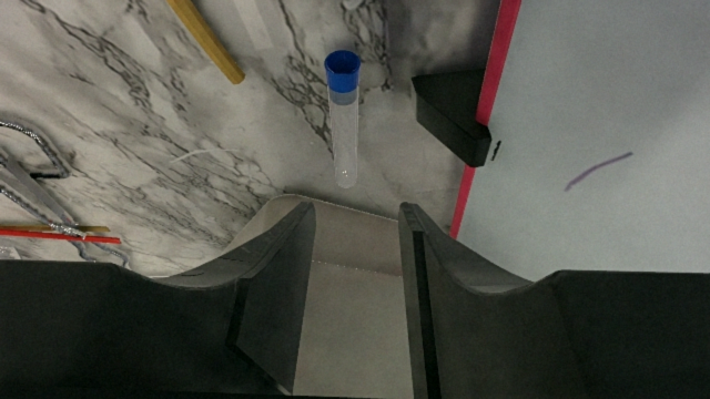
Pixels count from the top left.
The distance from the camera to the silver metal utensil at (60, 163) is 7.5 in.
From where the picture was taken, the yellow rubber tube at (219, 57) is about 5.2 in away.
The camera depth at pixel (335, 247) is 8.6 in.
Of pixel (287, 130) and pixel (249, 186), the one with the larger depth is pixel (249, 186).
